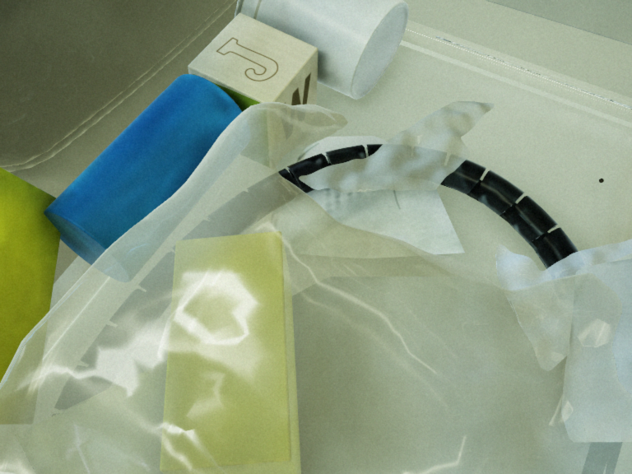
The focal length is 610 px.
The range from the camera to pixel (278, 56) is 0.192 m.
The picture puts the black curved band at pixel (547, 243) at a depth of 0.186 m.
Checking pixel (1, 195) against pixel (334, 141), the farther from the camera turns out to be pixel (334, 141).
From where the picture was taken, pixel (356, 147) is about 0.201 m away.
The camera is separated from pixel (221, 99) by 0.177 m.
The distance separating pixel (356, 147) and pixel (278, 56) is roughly 0.038 m.
